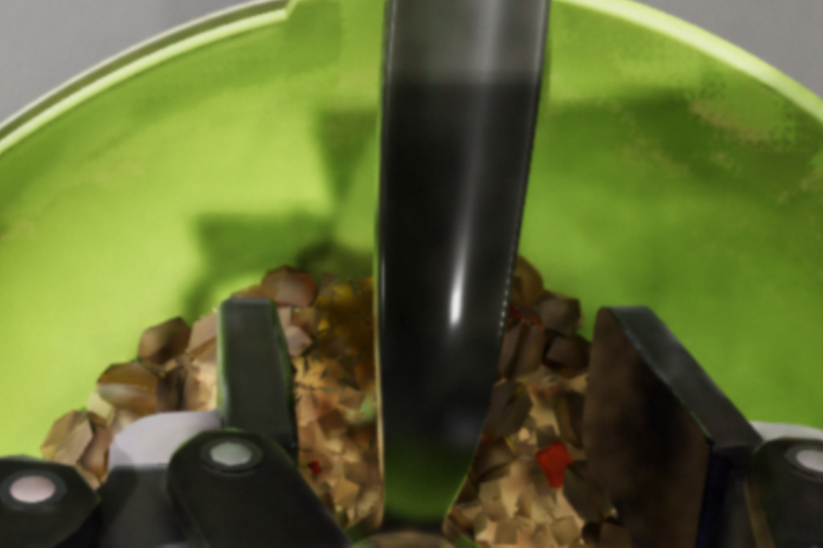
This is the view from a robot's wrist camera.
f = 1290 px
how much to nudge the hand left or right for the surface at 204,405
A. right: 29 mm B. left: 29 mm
B.
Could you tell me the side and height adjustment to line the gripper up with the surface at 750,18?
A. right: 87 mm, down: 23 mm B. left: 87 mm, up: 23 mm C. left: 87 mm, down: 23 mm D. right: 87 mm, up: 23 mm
D.
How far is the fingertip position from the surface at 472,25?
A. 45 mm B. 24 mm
A.
